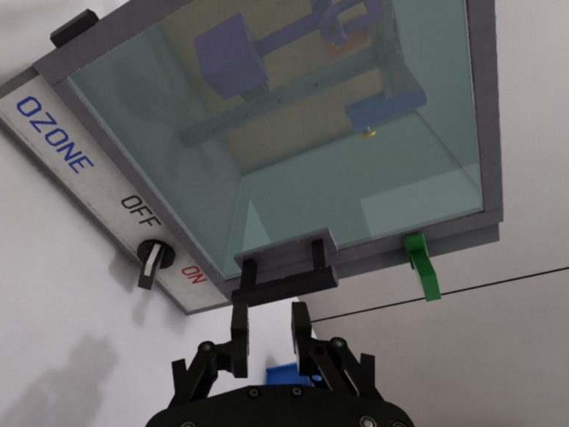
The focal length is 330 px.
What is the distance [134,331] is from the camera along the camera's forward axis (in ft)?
0.757

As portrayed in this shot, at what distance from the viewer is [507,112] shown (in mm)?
475

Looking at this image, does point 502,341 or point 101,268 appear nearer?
point 101,268

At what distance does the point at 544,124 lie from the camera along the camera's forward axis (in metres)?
0.479

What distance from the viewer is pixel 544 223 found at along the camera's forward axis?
0.543 m

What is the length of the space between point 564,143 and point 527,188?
0.073 m

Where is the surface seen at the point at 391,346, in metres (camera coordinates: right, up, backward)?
(0.213, -0.270, -0.688)

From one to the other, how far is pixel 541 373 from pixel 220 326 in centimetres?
68.0

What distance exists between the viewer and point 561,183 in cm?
51.3

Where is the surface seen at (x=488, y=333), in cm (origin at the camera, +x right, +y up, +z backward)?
(37.6, -22.3, -64.9)

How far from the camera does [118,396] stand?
0.202m

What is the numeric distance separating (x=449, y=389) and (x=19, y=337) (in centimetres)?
80.5

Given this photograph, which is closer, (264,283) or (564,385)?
(264,283)

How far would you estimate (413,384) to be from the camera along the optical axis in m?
0.731

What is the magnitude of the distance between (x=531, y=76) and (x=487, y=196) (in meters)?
0.362

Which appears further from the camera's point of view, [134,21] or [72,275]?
[72,275]

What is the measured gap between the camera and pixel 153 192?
200mm
